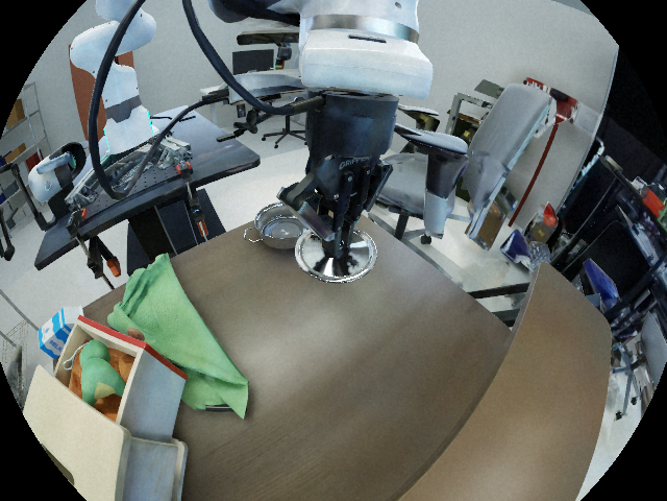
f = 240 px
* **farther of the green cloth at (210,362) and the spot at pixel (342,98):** The green cloth at (210,362).
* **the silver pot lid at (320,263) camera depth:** 10.8 in.
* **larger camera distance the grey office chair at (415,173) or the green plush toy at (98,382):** The grey office chair.
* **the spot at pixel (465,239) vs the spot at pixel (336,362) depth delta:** 52.2 in.
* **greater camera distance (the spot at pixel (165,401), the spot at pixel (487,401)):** The spot at pixel (165,401).
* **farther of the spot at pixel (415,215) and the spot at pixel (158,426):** The spot at pixel (415,215).
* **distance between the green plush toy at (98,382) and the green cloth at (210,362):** 5.0 in.
